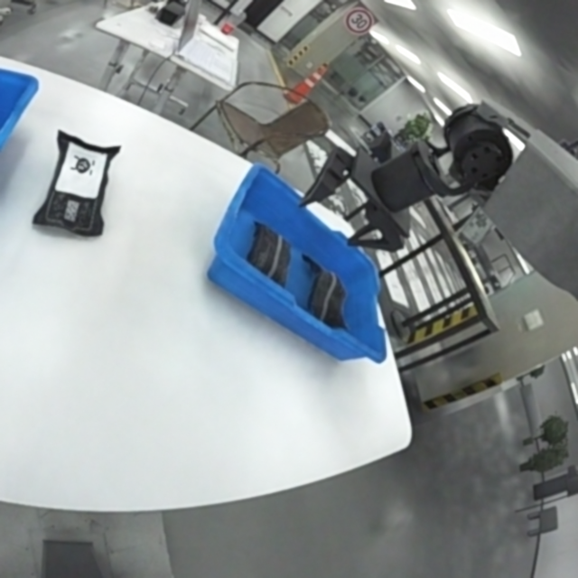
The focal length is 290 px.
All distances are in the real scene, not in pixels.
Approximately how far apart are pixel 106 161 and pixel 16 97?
0.171m

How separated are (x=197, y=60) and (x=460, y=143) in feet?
3.414

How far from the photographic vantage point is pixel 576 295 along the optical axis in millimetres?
177

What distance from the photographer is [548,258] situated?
0.602 ft

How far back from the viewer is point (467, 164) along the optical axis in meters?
0.212

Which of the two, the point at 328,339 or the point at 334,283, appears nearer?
the point at 328,339

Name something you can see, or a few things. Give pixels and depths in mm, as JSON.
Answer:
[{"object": "black white packet", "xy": [77, 207], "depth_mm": 250}, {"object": "laptop", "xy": [194, 57], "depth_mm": 805}]

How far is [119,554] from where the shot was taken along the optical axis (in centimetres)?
40.3

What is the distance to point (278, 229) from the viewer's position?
1.740 ft

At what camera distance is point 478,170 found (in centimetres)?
21.1

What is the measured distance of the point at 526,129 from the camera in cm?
16.7

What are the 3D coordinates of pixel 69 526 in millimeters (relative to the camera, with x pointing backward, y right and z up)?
(-366, -488, -528)

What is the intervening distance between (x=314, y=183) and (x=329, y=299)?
8.15 inches

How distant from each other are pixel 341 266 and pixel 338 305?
11.9cm

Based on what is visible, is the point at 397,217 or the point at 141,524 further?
the point at 141,524

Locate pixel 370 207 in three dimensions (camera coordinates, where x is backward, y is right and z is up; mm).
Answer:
(-312, 91, 91)

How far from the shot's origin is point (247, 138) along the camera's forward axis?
1.426 m

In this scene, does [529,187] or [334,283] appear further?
[334,283]
